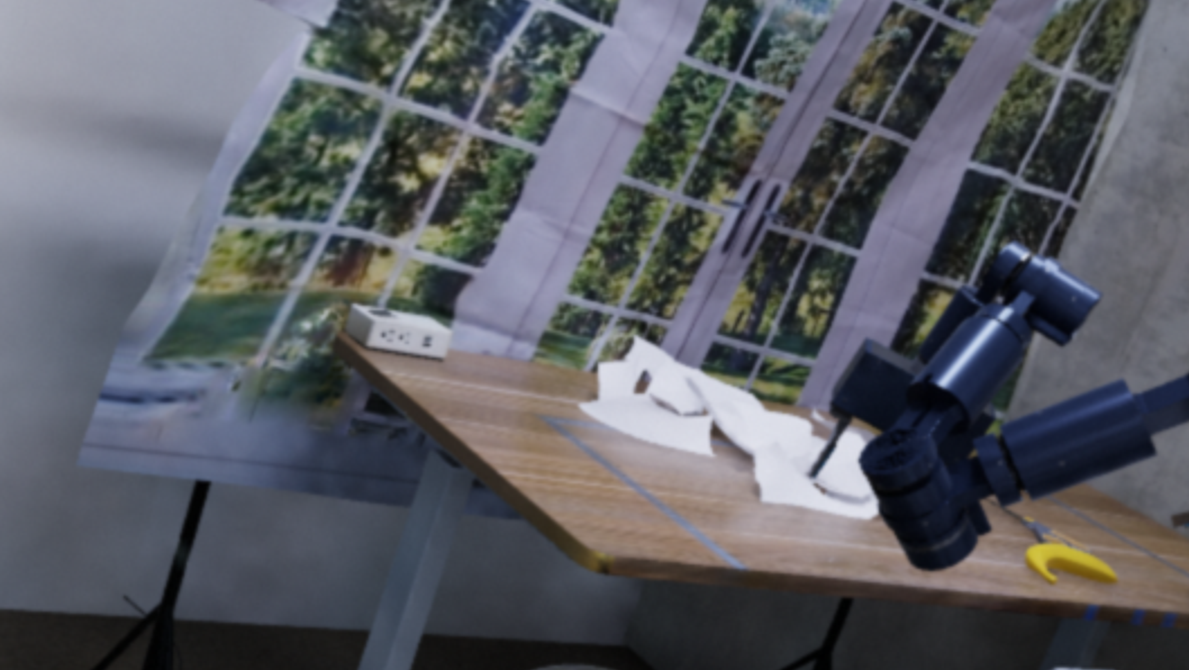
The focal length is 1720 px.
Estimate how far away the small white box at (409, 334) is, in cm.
254.7
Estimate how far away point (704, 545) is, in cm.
205.1
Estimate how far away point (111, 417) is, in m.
2.444
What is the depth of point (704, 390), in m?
2.600
